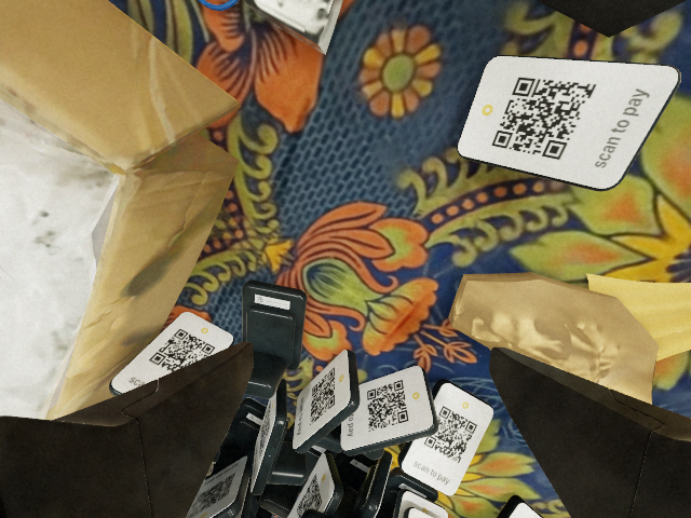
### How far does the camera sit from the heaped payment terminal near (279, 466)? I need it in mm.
It's roughly 483 millimetres from the lens.

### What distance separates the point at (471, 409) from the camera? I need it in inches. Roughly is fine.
Roughly 18 inches.

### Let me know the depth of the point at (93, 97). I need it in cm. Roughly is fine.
The camera is 23 centimetres from the point at (93, 97).

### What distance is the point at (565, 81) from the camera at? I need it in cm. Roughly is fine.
26 centimetres, roughly.

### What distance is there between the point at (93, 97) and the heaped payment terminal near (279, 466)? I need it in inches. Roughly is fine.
It comes to 21 inches.

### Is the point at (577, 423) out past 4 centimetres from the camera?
Yep.

